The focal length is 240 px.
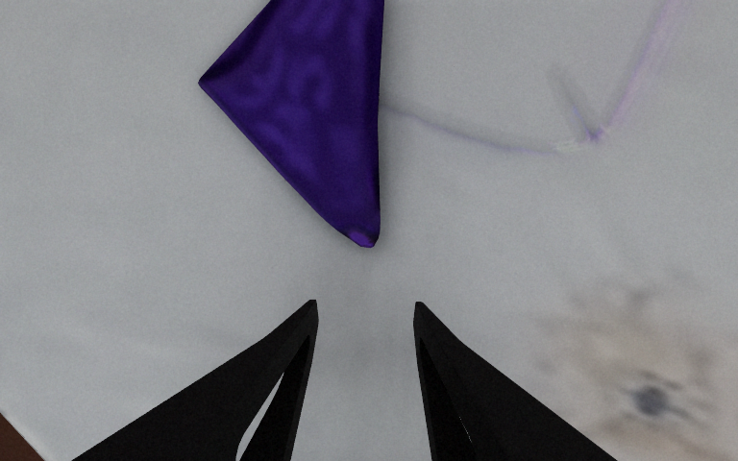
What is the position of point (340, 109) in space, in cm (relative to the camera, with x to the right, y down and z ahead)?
(-1.7, -7.4, 14.7)

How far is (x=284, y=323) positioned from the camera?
0.271 feet

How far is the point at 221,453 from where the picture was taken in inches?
1.76

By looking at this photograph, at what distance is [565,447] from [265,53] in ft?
0.703

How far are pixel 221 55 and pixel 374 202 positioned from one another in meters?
0.142

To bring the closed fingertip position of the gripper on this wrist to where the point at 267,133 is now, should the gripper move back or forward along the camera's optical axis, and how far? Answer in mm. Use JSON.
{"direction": "forward", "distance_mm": 49}

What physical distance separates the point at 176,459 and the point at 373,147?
14.1 cm

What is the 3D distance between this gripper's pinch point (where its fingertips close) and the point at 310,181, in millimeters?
91

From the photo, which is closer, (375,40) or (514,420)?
(514,420)

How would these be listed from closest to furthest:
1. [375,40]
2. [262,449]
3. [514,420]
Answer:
[514,420] → [262,449] → [375,40]

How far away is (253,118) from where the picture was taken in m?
0.158

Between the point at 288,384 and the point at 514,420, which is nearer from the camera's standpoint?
the point at 514,420

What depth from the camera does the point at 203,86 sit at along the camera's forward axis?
6.27 inches

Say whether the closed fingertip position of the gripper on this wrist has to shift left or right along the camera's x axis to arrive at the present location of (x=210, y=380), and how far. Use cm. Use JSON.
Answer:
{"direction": "left", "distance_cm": 3.5}

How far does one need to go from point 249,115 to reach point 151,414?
16.3 centimetres

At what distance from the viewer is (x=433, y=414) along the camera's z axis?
3.18 inches

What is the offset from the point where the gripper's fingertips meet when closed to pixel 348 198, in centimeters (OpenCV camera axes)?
(-1.2, -5.7, 4.3)

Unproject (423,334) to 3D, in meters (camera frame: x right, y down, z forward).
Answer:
(0.020, 0.039, 0.089)

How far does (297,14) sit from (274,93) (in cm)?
4.8

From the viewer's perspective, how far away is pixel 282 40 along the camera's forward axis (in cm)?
15.1

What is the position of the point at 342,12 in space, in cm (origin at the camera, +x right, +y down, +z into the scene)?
(-1.6, -13.0, 14.2)

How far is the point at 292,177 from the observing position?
15.7 centimetres

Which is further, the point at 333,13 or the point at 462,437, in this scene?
the point at 333,13

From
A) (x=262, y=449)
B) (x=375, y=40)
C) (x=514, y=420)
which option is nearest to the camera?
(x=514, y=420)

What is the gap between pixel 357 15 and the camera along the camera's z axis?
0.140m

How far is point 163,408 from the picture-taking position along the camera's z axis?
0.047 m

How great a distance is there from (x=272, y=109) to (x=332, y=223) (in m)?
0.085
